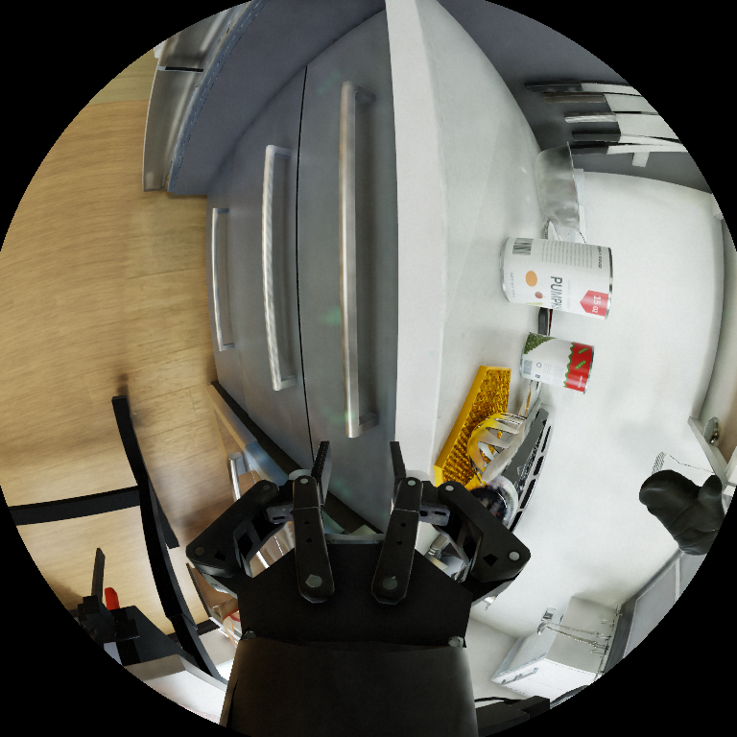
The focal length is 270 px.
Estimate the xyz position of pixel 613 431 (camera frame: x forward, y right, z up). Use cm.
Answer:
(51.6, 69.9, -17.9)

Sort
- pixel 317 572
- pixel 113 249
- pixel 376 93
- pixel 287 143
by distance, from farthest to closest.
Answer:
pixel 113 249 → pixel 287 143 → pixel 376 93 → pixel 317 572

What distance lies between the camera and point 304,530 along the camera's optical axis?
0.088 m

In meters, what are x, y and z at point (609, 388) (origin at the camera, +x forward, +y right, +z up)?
(0.515, 0.660, -0.054)

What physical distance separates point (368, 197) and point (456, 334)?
0.142 metres

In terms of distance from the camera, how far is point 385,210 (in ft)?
0.635

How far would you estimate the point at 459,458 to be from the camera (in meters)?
0.226

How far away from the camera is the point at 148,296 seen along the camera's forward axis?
0.635 metres

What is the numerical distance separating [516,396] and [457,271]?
0.315m

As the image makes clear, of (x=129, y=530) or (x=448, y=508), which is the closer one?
(x=448, y=508)

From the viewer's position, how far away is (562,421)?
2.088ft

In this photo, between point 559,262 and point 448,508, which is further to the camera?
point 559,262

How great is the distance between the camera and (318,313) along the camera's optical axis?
0.292 meters

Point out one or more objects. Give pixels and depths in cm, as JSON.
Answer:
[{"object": "black oven mitt", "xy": [643, 492], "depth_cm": 24.6}, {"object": "knife", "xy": [576, 149], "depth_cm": 30.9}, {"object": "counter drawer", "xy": [262, 175], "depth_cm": 33.1}, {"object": "pumpkin can", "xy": [577, 265], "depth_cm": 17.2}]

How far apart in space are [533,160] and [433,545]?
0.644 m

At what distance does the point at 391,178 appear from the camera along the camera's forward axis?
18.0 centimetres

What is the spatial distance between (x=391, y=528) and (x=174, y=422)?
100.3 cm

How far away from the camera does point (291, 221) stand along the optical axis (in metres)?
0.294
